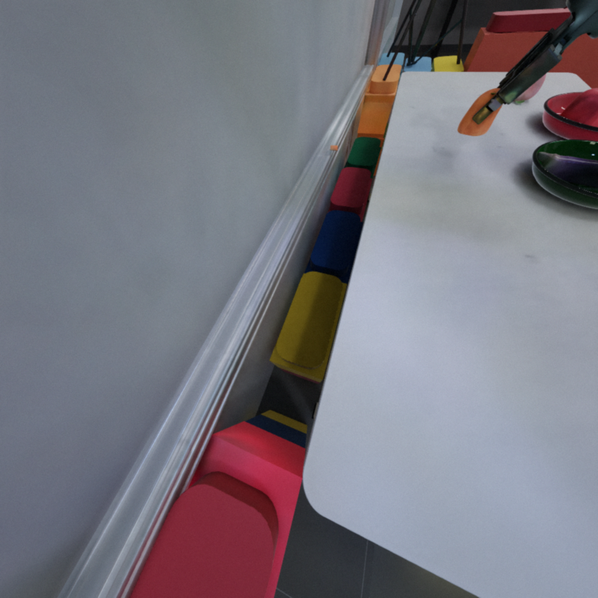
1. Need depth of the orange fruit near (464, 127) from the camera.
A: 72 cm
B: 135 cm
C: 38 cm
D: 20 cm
C: 38 cm
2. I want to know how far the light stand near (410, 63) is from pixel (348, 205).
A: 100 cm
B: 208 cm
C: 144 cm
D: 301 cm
A: 100 cm
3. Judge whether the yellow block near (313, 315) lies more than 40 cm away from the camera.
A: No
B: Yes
B: Yes
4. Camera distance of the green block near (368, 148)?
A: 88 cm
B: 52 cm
A: 88 cm
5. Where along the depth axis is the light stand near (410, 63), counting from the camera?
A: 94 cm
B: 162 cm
A: 94 cm
